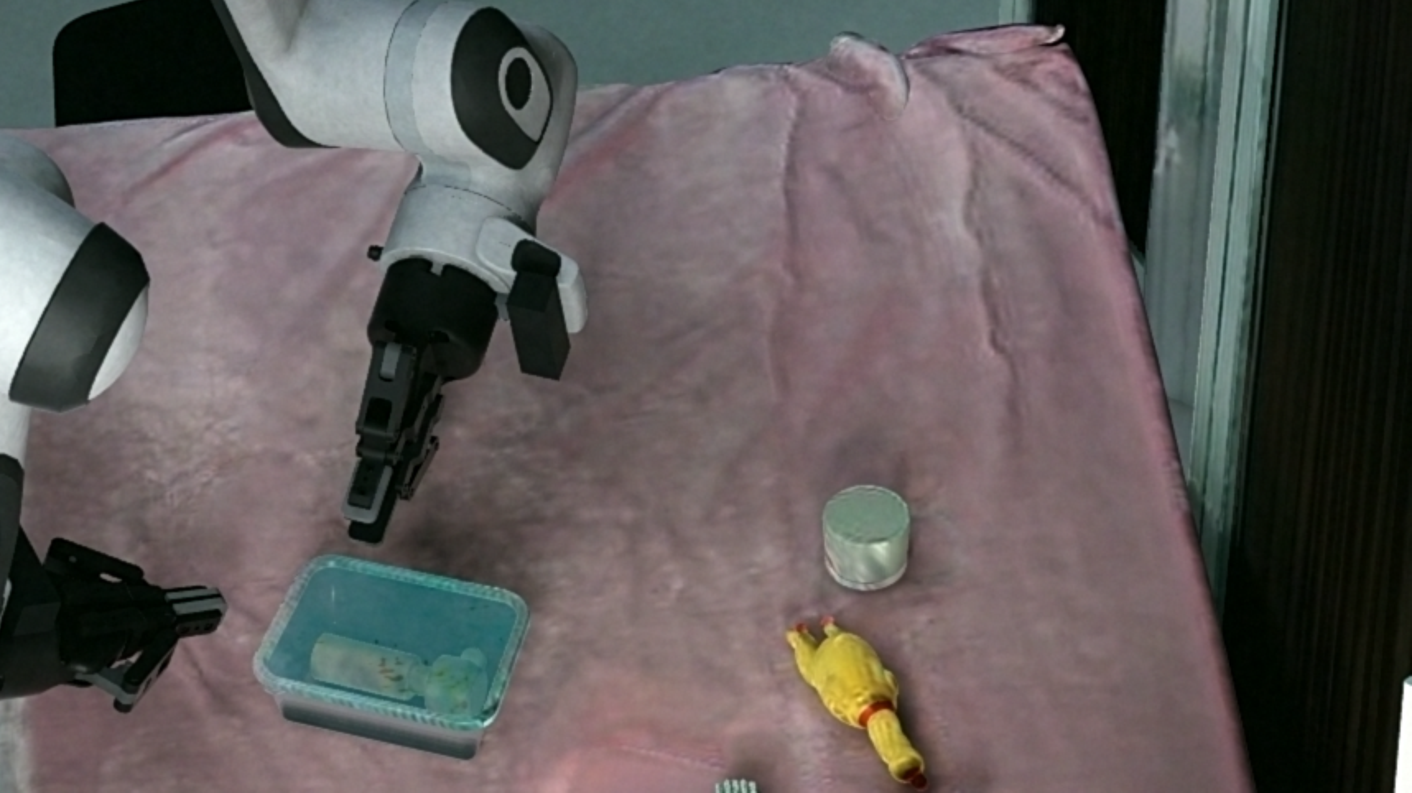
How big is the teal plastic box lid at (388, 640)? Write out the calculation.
Actual size: about 15.1 cm
Endpoints: (275, 618), (514, 666)
Size in the image = sqrt((514 - 275)^2 + (666 - 618)^2) = 244 px
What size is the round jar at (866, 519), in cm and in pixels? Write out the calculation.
Actual size: about 6.1 cm
Endpoints: (866, 485), (866, 581)
Size in the image = 581 - 485 = 96 px
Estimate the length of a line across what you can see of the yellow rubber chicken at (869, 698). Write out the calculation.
Actual size: about 4.2 cm
Endpoints: (842, 720), (896, 679)
Size in the image = sqrt((896 - 842)^2 + (720 - 679)^2) = 68 px
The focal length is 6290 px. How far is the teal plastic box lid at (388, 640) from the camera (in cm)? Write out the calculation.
Distance from the camera = focal length * actual size / size in the image = 6290 * 15.1 / 244 = 389.3 cm
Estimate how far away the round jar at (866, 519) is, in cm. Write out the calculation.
Distance from the camera = focal length * actual size / size in the image = 6290 * 6.1 / 96 = 399.7 cm
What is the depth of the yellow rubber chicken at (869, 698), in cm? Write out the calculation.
Distance from the camera = focal length * actual size / size in the image = 6290 * 4.2 / 68 = 388.5 cm
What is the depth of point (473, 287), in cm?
387.7
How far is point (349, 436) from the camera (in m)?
3.983
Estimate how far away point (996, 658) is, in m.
3.822
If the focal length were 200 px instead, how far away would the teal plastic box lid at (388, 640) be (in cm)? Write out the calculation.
Distance from the camera = focal length * actual size / size in the image = 200 * 15.1 / 244 = 12.4 cm
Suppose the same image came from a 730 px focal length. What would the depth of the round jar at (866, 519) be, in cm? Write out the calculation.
Distance from the camera = focal length * actual size / size in the image = 730 * 6.1 / 96 = 46.4 cm
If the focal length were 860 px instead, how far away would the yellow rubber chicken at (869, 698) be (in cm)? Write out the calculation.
Distance from the camera = focal length * actual size / size in the image = 860 * 4.2 / 68 = 53.1 cm
